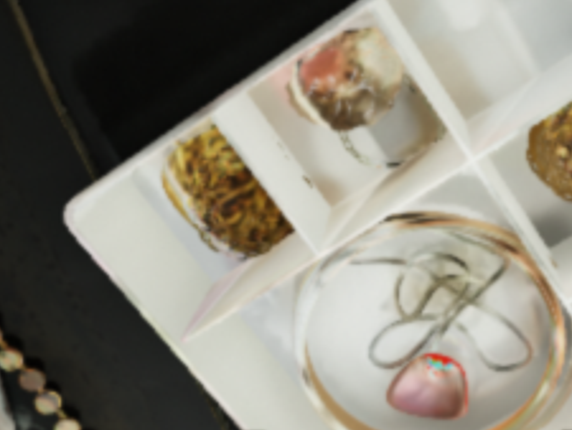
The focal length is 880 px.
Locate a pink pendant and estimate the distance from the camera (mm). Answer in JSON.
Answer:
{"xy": [428, 382], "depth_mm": 211}

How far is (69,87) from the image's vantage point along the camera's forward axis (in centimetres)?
20.7

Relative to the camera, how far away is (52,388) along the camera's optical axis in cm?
23.5

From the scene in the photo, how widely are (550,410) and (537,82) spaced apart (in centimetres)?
7.8

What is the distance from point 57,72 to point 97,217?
3.7cm

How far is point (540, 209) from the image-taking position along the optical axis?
0.199 metres

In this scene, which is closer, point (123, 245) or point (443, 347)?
point (123, 245)

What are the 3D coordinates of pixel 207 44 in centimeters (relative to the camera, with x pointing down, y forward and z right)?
(-3.7, 19.9, -1.7)

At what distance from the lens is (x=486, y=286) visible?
0.673ft

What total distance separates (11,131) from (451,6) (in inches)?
4.08

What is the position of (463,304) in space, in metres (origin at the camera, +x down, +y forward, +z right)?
(0.021, 0.207, 0.043)

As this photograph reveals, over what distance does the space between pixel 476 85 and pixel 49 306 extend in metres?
0.118

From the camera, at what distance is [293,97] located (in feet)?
0.621

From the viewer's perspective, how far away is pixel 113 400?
234 millimetres

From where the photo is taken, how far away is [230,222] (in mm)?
203

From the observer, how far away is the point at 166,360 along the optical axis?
22.8cm
